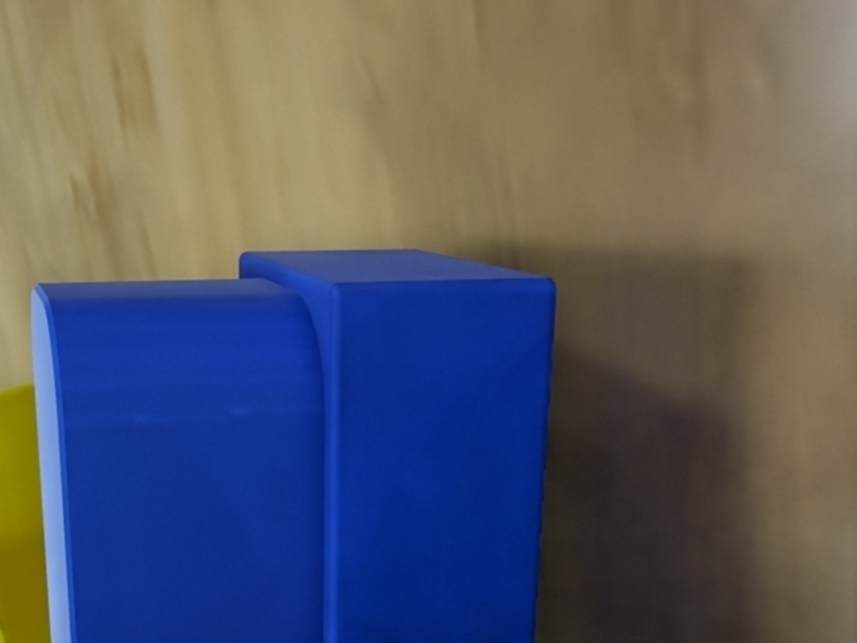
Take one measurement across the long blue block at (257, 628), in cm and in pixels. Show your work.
Real span ≈ 4.1 cm
Endpoints: (50, 628), (535, 628)
Apparent span = 535 - 50 = 485 px
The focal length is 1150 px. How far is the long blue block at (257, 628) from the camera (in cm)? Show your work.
Depth = focal length · real span / apparent span = 1150 · 4.1 / 485 = 9.7 cm
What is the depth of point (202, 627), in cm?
9.1
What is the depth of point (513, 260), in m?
0.131
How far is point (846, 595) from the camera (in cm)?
11.6
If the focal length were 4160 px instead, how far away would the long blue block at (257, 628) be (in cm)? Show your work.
Depth = focal length · real span / apparent span = 4160 · 4.1 / 485 = 35.2 cm
